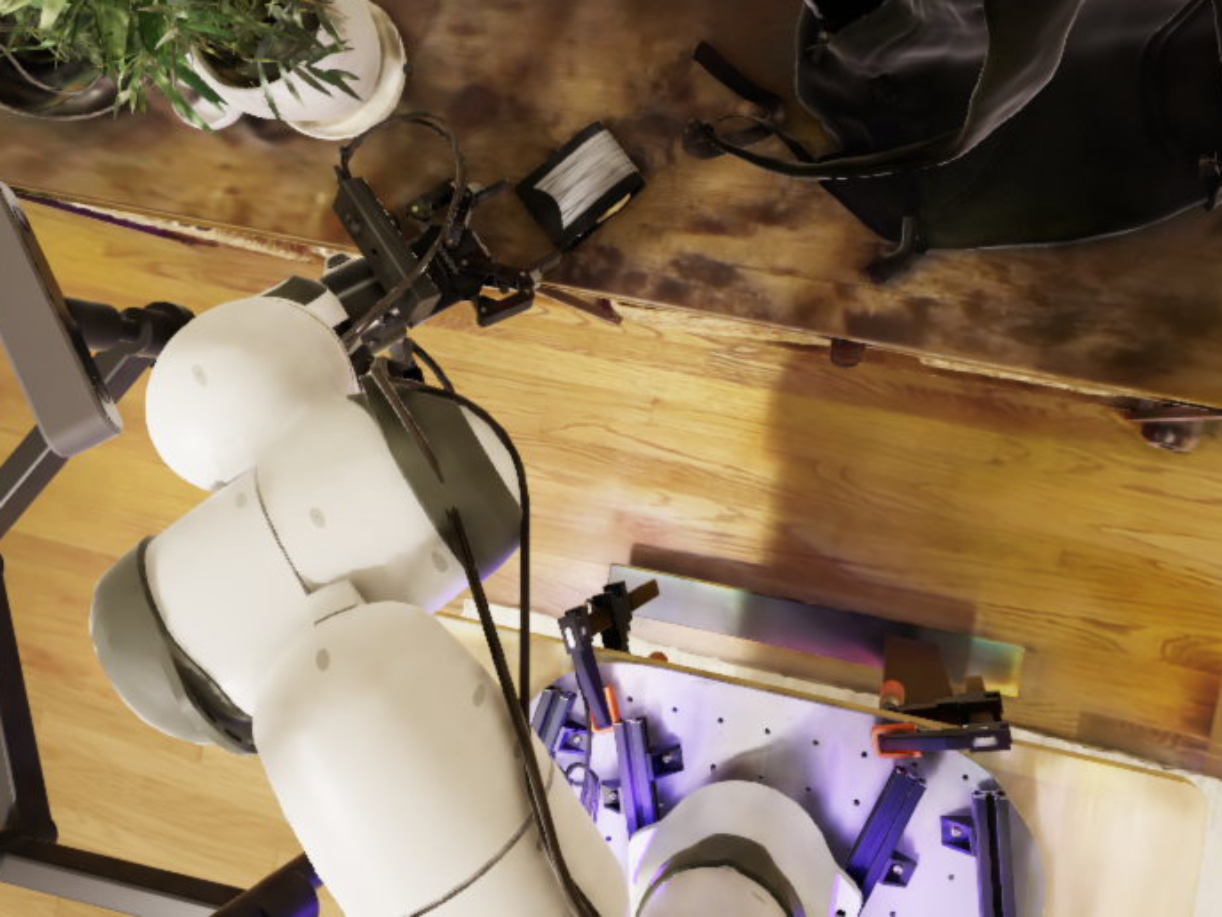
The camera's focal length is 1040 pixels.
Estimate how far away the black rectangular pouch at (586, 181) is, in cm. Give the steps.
Physical size: about 11.4 cm
Edge pixels: (536, 223), (623, 151)
Size in pixels = sqrt((623 - 536)^2 + (223 - 151)^2) = 113 px
Distance from the camera = focal length * physical size / size in pixels = 1040 * 11.4 / 113 = 104.9 cm
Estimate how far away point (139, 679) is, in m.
0.470
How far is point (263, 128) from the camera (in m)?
1.170
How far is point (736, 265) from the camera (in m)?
1.044
